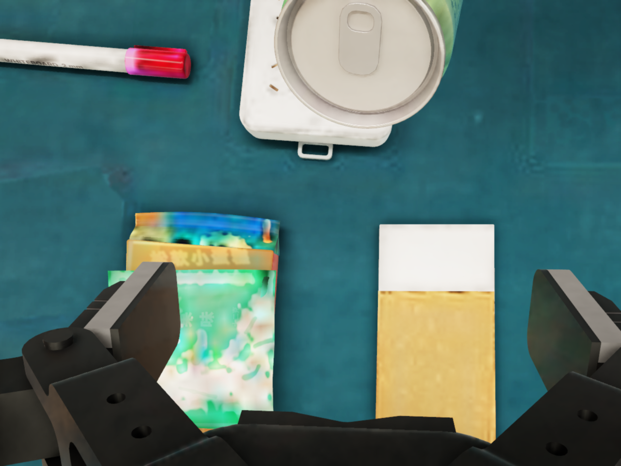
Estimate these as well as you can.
What depth does the camera see the spot at (163, 4) at in m? Tell me briefly. Answer: 0.406 meters from the camera.
What depth does the camera see the spot at (415, 62) at in m? Tell me briefly. Answer: 0.194 meters from the camera.
What depth does the camera see the spot at (553, 384) at in m? Tell me briefly. Answer: 0.130 meters from the camera.
